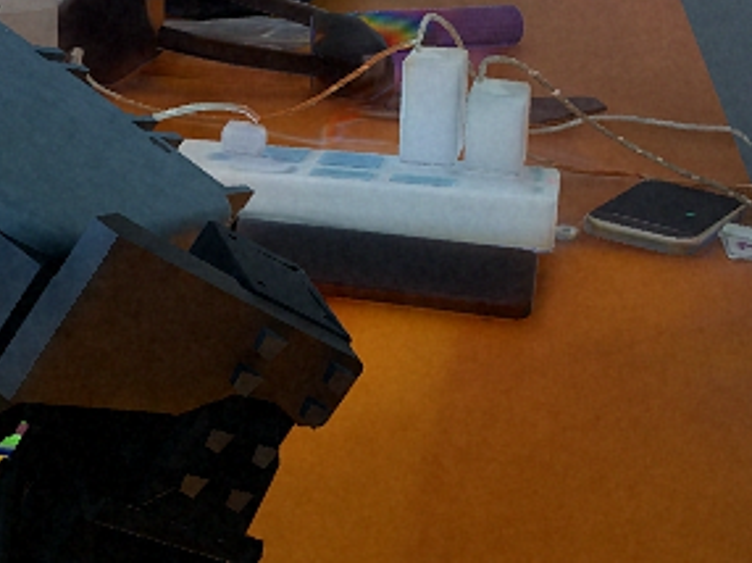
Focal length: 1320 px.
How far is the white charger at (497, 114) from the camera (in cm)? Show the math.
Physical size ≈ 5.2 cm
Endpoints: (494, 173), (499, 79)
Size in the image = √((499 − 494)² + (173 − 79)²) = 94 px
Distance = focal length × physical size / size in the image = 1320 × 5.2 / 94 = 73.0 cm
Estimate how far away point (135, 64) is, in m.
1.032
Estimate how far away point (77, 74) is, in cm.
27.6
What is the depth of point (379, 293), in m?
0.586
